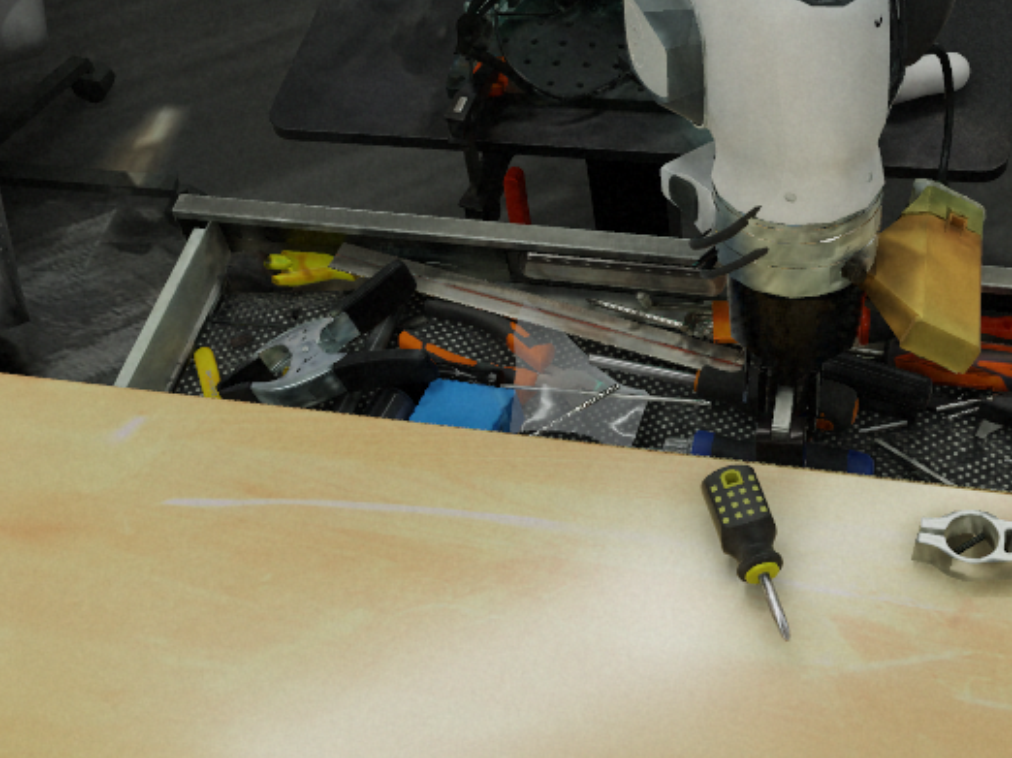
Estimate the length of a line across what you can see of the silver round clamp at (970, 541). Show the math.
Actual span ≈ 3.6 cm
Endpoints: (970, 509), (970, 581)
Span in pixels = 581 − 509 = 72 px
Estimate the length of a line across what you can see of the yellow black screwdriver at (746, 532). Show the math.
Actual span ≈ 9.5 cm
Endpoints: (723, 467), (786, 641)
Span in pixels = √((786 − 723)² + (641 − 467)²) = 185 px
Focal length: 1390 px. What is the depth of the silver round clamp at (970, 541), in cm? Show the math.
Depth = focal length × actual span / span in pixels = 1390 × 3.6 / 72 = 69.5 cm
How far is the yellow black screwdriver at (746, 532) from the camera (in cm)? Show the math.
Depth = focal length × actual span / span in pixels = 1390 × 9.5 / 185 = 71.4 cm
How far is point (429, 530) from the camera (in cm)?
74.0
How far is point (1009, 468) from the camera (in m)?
0.87
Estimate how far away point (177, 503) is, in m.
0.77
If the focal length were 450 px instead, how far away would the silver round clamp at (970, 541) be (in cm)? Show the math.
Depth = focal length × actual span / span in pixels = 450 × 3.6 / 72 = 22.5 cm
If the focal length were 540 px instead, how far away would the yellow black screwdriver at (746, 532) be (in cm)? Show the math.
Depth = focal length × actual span / span in pixels = 540 × 9.5 / 185 = 27.7 cm
